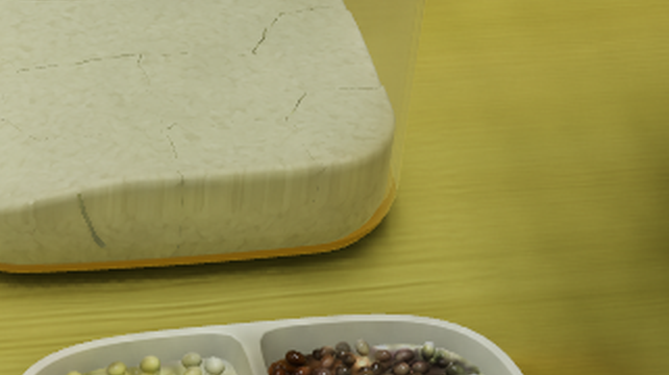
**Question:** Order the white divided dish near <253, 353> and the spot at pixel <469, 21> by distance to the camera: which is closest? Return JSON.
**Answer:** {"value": "white divided dish near <253, 353>"}

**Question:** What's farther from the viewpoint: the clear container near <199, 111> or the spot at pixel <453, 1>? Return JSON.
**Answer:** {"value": "spot at pixel <453, 1>"}

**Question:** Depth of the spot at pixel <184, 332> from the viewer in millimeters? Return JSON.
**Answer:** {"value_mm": 1138}

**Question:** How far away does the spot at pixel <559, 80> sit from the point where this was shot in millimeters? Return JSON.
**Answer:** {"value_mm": 1291}

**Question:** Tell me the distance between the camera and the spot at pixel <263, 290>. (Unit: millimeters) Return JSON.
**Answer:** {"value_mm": 1187}

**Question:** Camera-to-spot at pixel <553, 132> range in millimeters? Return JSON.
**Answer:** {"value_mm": 1267}

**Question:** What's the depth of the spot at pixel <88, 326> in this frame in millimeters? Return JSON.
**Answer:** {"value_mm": 1167}

